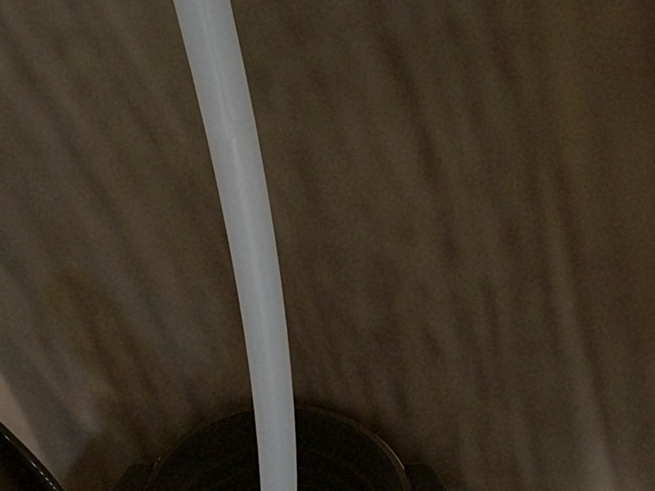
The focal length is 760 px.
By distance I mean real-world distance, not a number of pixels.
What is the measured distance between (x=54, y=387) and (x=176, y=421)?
20 mm

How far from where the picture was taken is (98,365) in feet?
0.361

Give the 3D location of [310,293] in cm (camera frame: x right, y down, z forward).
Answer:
(-0.2, 0.6, 9.3)

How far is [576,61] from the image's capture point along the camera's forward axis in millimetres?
71

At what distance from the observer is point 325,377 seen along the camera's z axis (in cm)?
10.0

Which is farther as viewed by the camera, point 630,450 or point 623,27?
point 630,450

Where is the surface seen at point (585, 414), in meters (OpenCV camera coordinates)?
(0.031, 0.020, 0.092)

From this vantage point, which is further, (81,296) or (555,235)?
(81,296)

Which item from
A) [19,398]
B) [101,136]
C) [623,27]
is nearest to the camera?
[623,27]

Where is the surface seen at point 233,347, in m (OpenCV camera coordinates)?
(-0.013, 0.014, 0.101)

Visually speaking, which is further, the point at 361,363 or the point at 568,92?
the point at 361,363

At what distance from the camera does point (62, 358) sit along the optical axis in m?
0.112

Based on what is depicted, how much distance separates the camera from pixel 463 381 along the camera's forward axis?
0.094 meters

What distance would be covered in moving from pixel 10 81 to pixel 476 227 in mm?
57

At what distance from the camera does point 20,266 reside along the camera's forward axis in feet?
0.342

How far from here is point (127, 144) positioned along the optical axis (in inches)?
3.51

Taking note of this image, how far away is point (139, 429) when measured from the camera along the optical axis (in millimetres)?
115

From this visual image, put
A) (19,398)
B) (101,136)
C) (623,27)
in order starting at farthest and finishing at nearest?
(19,398), (101,136), (623,27)

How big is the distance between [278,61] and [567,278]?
3.9cm

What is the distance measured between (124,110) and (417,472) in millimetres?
55

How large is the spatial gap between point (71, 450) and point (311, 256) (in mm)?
61

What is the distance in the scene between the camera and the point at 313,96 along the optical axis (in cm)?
8.0

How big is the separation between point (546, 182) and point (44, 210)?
0.063 meters
